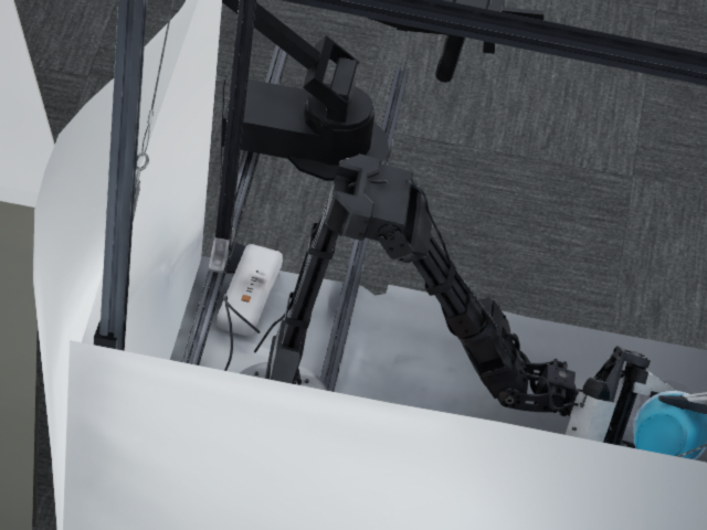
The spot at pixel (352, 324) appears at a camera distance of 3.52 meters.
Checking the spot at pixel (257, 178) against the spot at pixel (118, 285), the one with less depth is the spot at pixel (118, 285).
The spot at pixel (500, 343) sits 3.16 meters from the camera.
